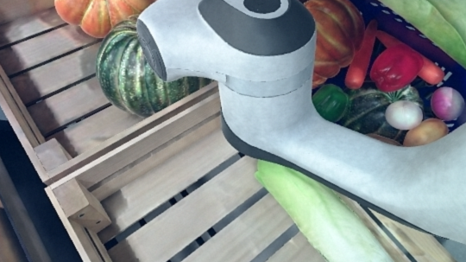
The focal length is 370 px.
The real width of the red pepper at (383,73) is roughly 9.5 cm.
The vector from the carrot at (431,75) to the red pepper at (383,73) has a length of 9.5 cm.
